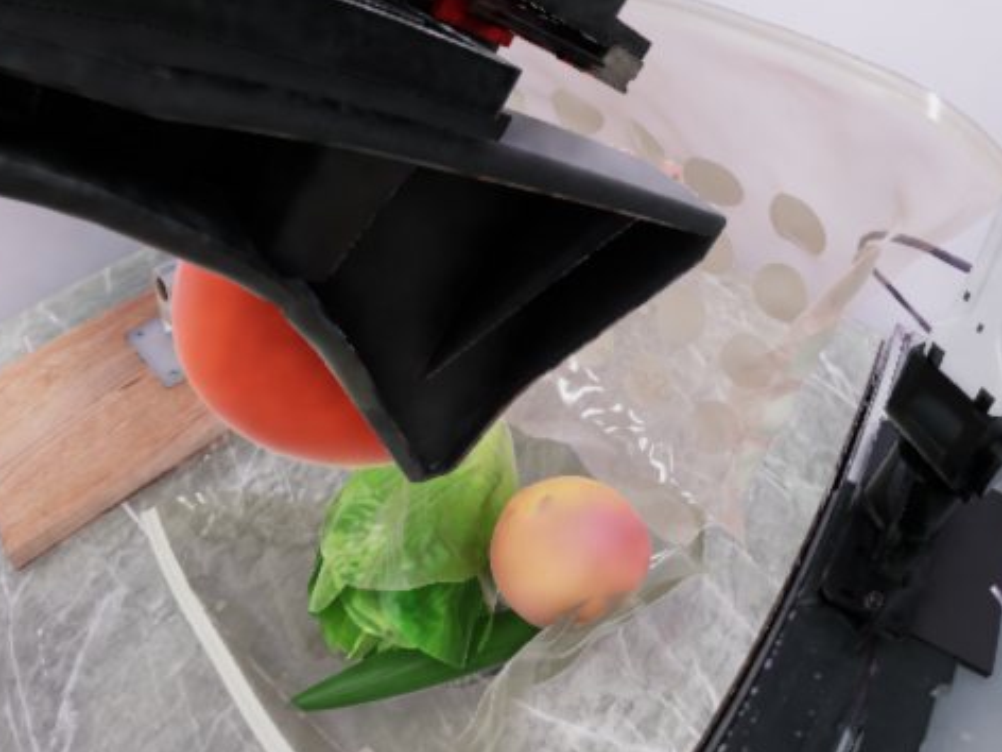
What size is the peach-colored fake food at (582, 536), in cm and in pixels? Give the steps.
True span ≈ 7.3 cm
Opposite edges: (501, 592), (630, 504)
Span in pixels = sqrt((630 - 501)^2 + (592 - 504)^2) = 156 px
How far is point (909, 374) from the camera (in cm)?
31.3
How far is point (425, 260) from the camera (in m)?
0.086
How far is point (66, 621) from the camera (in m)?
0.273
